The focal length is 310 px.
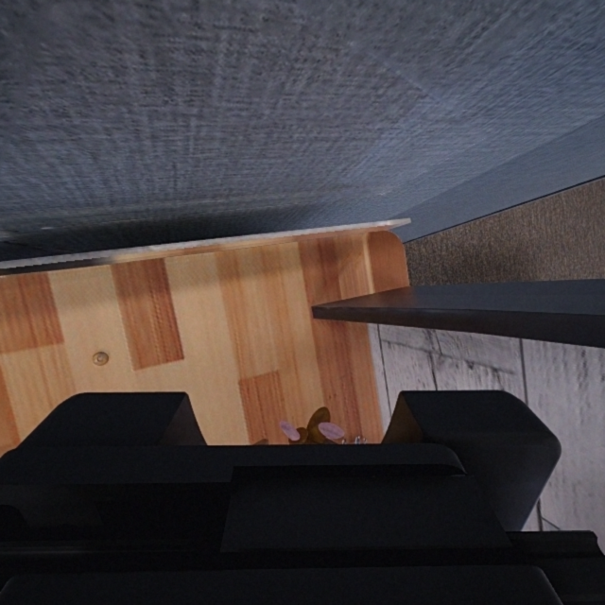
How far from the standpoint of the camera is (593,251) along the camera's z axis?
1.241 meters

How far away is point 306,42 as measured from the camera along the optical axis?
9.0cm

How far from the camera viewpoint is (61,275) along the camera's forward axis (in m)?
0.172

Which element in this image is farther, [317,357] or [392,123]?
[317,357]

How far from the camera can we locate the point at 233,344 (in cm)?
20.7

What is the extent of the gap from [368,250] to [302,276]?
6.0 cm

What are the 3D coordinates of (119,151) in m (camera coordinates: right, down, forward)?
(-0.075, -0.062, 0.125)

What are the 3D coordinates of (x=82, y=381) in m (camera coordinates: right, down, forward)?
(-0.127, 0.046, 0.176)

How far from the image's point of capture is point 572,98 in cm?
16.7

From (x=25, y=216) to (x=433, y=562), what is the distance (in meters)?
0.226

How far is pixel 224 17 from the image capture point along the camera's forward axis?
7.7cm

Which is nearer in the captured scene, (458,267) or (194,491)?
(194,491)

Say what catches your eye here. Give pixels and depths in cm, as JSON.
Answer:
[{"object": "lumpy orange-brown toy", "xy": [322, 430], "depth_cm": 13.8}]

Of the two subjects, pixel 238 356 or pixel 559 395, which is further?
pixel 238 356

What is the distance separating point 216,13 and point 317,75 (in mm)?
40

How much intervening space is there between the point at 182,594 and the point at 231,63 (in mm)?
118

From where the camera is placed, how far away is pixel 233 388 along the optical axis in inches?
8.18

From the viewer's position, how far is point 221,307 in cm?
20.4
